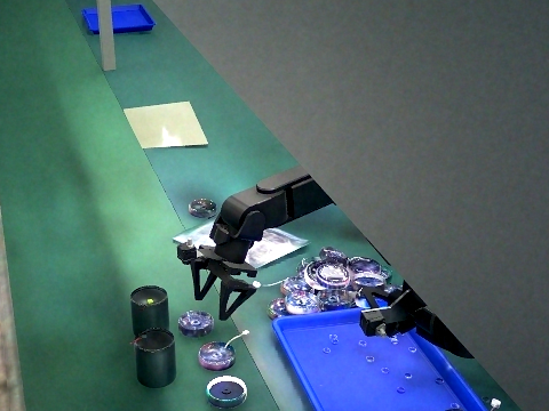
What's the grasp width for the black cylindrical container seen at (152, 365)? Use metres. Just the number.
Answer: 0.07
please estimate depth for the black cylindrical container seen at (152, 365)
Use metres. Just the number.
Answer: 1.44
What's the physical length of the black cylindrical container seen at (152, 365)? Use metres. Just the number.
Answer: 0.10
